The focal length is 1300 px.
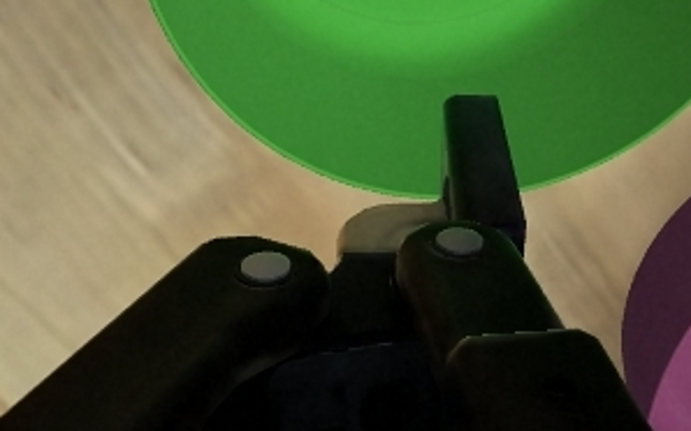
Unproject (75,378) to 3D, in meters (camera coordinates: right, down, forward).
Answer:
(-0.021, 0.013, 0.103)

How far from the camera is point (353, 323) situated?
0.121 meters

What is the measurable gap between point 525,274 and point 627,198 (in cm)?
19.4

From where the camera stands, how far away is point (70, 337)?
0.301 metres

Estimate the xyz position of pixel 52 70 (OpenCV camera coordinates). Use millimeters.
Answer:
(-61, -30, 271)

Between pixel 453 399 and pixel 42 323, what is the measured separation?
0.209 meters

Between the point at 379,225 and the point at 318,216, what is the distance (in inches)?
6.26

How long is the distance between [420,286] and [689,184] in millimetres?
204

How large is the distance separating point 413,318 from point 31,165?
0.178m

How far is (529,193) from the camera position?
0.990ft

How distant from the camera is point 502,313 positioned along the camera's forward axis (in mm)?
113

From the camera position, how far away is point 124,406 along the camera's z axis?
0.101m

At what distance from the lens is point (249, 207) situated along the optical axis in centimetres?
29.3

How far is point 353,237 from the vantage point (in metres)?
0.136

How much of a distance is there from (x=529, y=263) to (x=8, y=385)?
4.91 inches

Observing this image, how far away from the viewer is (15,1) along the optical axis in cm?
26.3

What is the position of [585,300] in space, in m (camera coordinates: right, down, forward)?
(0.059, 0.021, 0.318)

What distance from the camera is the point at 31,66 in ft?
0.886
